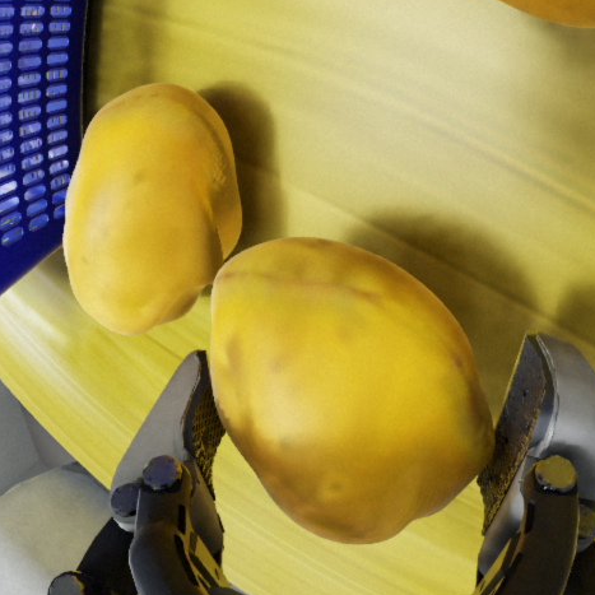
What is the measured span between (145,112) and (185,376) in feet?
0.260

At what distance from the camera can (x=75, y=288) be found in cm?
14.3

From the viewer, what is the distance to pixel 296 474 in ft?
0.301

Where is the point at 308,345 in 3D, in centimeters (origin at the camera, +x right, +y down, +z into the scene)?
(0.2, 1.0, 9.3)

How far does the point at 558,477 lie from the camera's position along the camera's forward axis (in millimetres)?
66

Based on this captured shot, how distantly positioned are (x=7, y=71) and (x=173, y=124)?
92 millimetres

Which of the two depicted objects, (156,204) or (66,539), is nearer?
(156,204)

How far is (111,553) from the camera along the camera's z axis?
80 mm

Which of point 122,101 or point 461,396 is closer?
point 461,396

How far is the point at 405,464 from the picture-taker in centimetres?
9.5

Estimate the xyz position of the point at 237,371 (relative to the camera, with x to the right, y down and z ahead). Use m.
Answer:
(-0.013, 0.016, 0.100)

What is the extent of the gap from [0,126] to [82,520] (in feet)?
1.274

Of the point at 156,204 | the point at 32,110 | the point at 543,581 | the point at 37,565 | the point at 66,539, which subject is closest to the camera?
the point at 543,581

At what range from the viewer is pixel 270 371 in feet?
0.307

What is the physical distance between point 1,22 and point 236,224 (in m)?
0.129

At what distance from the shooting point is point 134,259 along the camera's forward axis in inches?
5.29

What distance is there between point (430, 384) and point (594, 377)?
0.034 meters

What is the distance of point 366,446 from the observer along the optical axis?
0.293 feet

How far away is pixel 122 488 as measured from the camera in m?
0.086

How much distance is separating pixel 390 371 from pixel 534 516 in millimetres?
40

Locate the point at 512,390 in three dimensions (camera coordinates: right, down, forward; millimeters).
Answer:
(50, 22, 98)

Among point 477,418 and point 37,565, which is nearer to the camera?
point 477,418

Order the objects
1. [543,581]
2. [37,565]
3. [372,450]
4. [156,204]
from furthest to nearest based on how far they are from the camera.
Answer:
[37,565] > [156,204] > [372,450] > [543,581]
